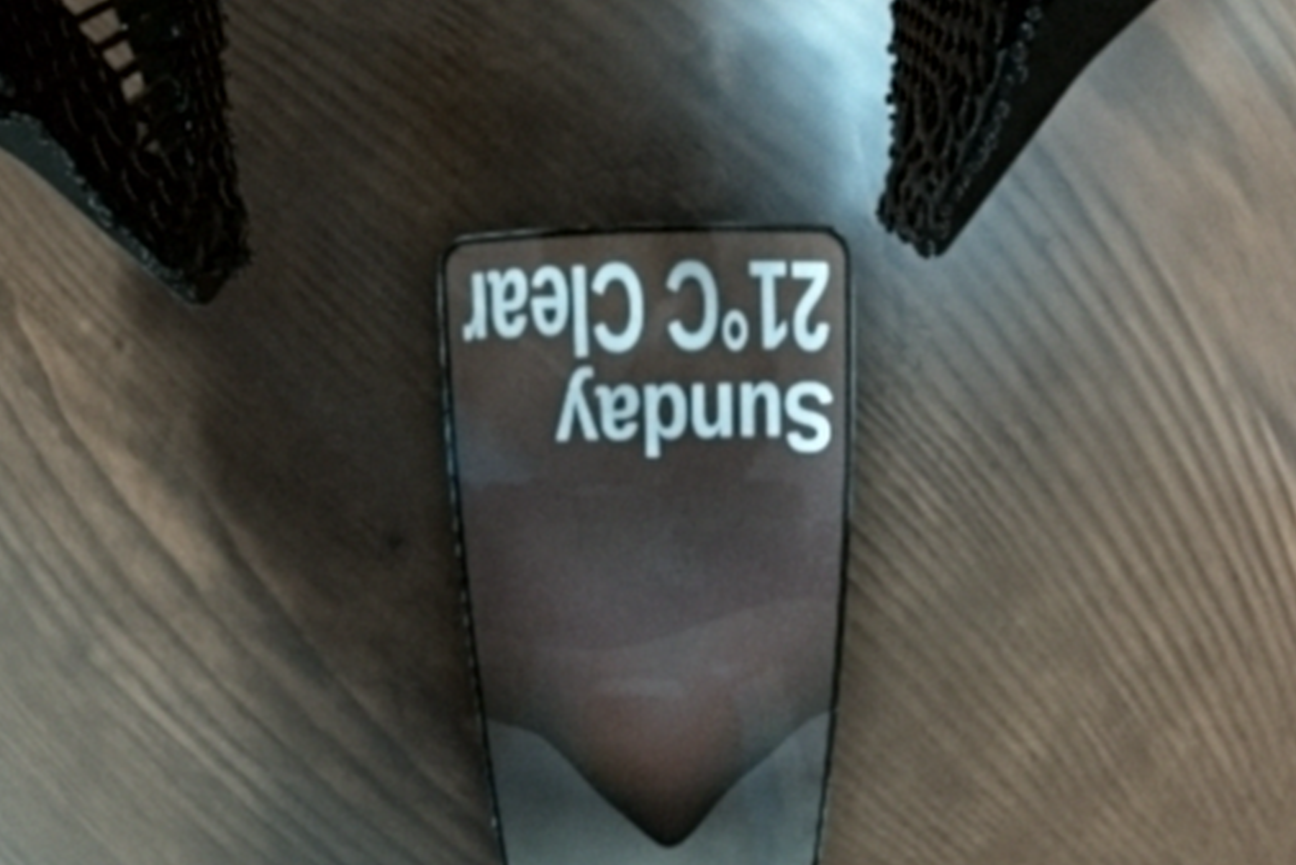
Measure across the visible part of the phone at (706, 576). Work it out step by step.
Real span ≈ 7.7 cm
Edge pixels: (460, 576), (846, 576)
Span in pixels = 846 - 460 = 386 px
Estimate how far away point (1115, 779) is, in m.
0.161
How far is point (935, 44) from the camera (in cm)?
6.1
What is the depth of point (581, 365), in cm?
13.0
